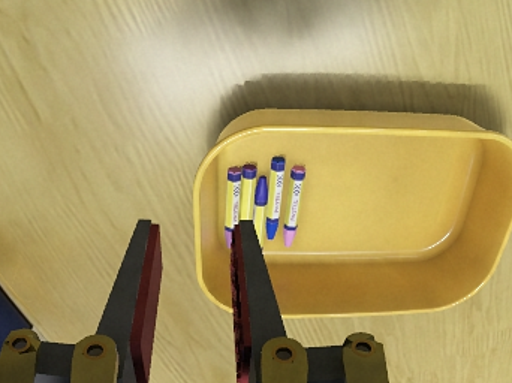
The yellow plastic tray at pixel <416, 222>: how far in front of the fingers, along the direction the hand points in cm?
16.8

Is the spot at pixel <267, 256> less than 9.3 centimeters from the gripper's fingertips?
no

I need to line up with the yellow plastic tray at pixel <416, 222>. How far sideways in cm? Use signs: + is right.
18.7

Is the target, the spot at pixel <337, 213>, left or right of where the fingers are?
right

How far does the TCP still need to travel forward to reach the level of the spot at pixel <337, 213> in cm?
17.3

